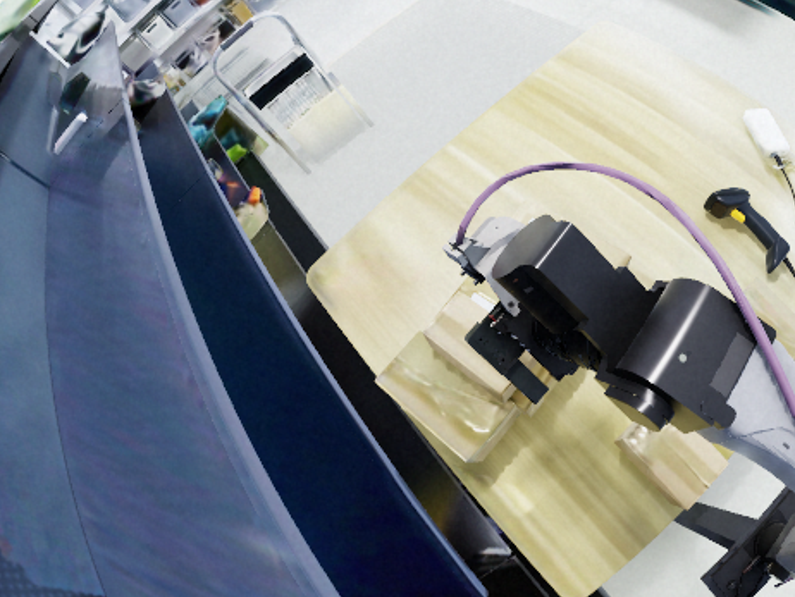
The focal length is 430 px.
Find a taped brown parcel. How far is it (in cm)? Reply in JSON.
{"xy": [463, 420], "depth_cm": 55.1}
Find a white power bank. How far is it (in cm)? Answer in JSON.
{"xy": [764, 126], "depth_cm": 59.9}
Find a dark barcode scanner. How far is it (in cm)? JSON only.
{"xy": [735, 198], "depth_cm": 56.0}
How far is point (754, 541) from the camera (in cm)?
40.6
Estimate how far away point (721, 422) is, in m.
0.168
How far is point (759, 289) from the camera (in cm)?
49.8
